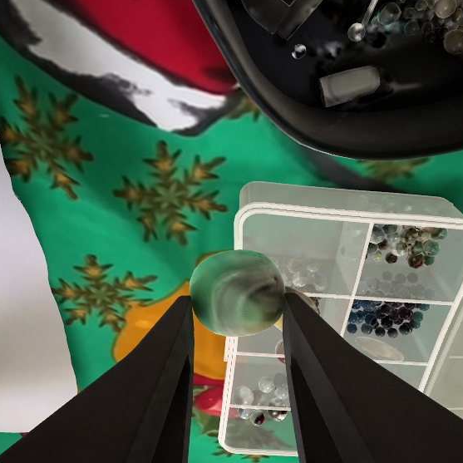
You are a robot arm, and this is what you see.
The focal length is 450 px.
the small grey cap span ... 2 centimeters
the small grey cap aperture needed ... 1 centimeter
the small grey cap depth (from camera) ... 15 centimeters
